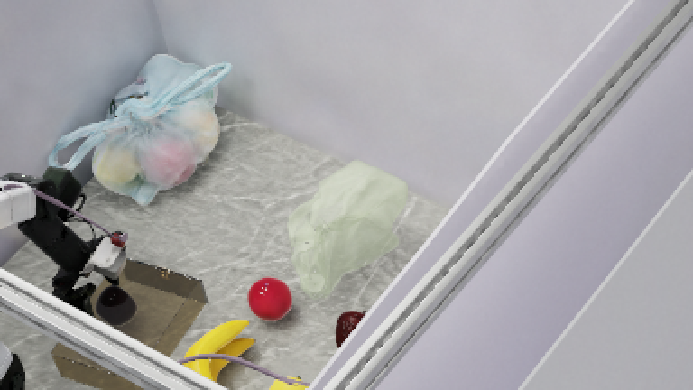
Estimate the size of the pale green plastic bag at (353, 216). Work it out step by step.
Actual span ≈ 23.2 cm
Edges: (290, 262), (405, 180)
Span in the image = √((405 - 290)² + (262 - 180)²) = 141 px
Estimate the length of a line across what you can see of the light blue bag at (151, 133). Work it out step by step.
Actual span ≈ 31.0 cm
Edges: (97, 182), (230, 65)
Span in the image = √((230 - 97)² + (182 - 65)²) = 177 px
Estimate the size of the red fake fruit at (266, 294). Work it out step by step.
Actual span ≈ 7.3 cm
Edges: (254, 282), (285, 313)
Span in the image = √((285 - 254)² + (313 - 282)²) = 44 px
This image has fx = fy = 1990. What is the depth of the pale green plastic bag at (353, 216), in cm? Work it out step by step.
Distance = focal length · actual span / span in the image = 1990 · 23.2 / 141 = 327.4 cm
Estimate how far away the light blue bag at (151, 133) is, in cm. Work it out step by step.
Distance = focal length · actual span / span in the image = 1990 · 31.0 / 177 = 348.5 cm
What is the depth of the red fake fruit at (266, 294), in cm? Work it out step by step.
Distance = focal length · actual span / span in the image = 1990 · 7.3 / 44 = 330.2 cm
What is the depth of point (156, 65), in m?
3.560
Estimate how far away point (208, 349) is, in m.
3.188
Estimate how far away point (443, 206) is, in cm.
343.4
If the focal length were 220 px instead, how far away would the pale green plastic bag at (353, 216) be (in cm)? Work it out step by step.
Distance = focal length · actual span / span in the image = 220 · 23.2 / 141 = 36.2 cm
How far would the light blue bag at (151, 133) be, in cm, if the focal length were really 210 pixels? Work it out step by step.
Distance = focal length · actual span / span in the image = 210 · 31.0 / 177 = 36.8 cm
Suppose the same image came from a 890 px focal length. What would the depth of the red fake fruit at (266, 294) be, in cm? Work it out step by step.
Distance = focal length · actual span / span in the image = 890 · 7.3 / 44 = 147.7 cm
